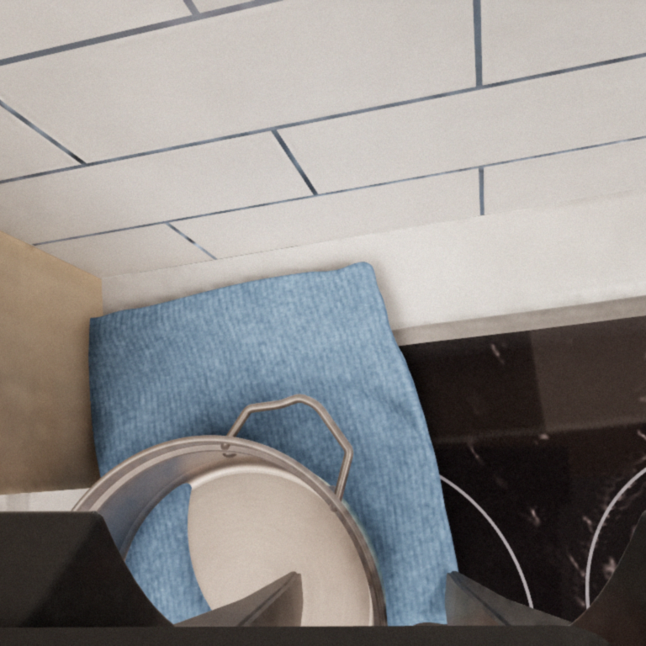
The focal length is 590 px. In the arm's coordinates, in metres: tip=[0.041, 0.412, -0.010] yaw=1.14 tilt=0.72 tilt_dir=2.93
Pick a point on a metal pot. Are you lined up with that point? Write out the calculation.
Metal pot: pixel (229, 524)
Spot straight below the gripper: (389, 567)
Error right in the picture ≈ -0.052 m
Error up in the picture ≈ 0.012 m
Picture right, in the arm's axes = (cos(yaw), sin(yaw)) = (cos(1.14), sin(1.14)) = (0.418, 0.909)
Picture up, in the arm's axes = (-sin(yaw), cos(yaw)) = (-0.909, 0.418)
Move = error right × picture right + error up × picture up = -0.052 × (0.418, 0.909) + 0.012 × (-0.909, 0.418) = (-0.033, -0.042) m
New position = tip + move = (0.041, 0.412) + (-0.033, -0.042) = (0.008, 0.370) m
Distance to move = √((-0.033)² + (-0.042)²) = 0.053 m
Lined up (within 0.02 m)? 0.053 ≥ 0.02, so no
